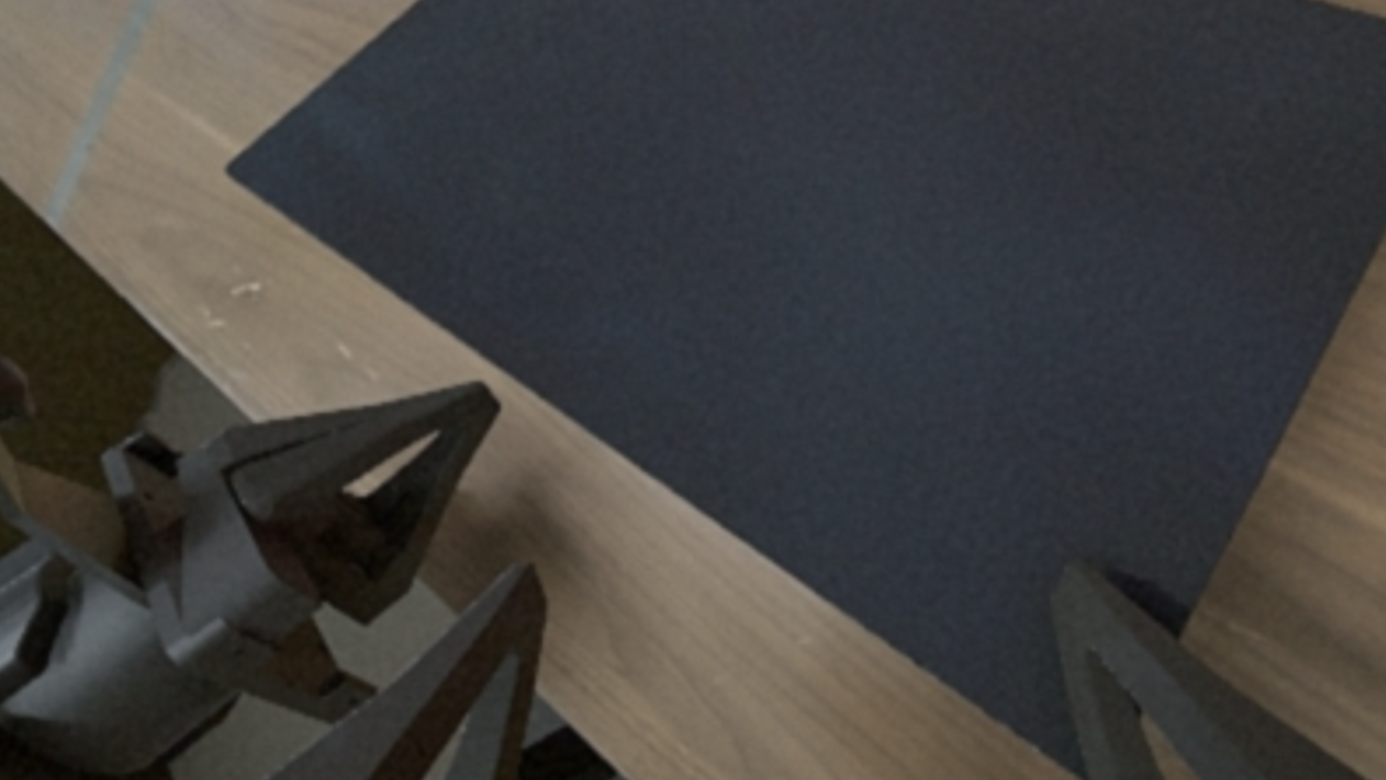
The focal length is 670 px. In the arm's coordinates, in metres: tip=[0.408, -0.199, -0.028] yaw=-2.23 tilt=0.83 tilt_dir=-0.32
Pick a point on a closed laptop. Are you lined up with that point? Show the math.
Closed laptop: pixel (1002, 281)
Spot straight below the gripper: (819, 572)
Offset right in the image: about 0.037 m
Offset up in the image: about 0.068 m
Image right, in the arm's axes = (cos(yaw), sin(yaw)) = (cos(-2.23), sin(-2.23)) = (-0.612, -0.790)
Image up, in the arm's axes = (-sin(yaw), cos(yaw)) = (0.790, -0.612)
Move = offset right * image right + offset up * image up = 0.037 * (-0.612, -0.790) + 0.068 * (0.790, -0.612) = (0.031, -0.071) m
Goal = tip + move = (0.408, -0.199) + (0.031, -0.071) = (0.439, -0.270) m
Distance to move = sqrt(0.031^2 + (-0.071)^2) = 0.077 m
Lined up (within 0.02 m)? 0.077 >= 0.02, so no
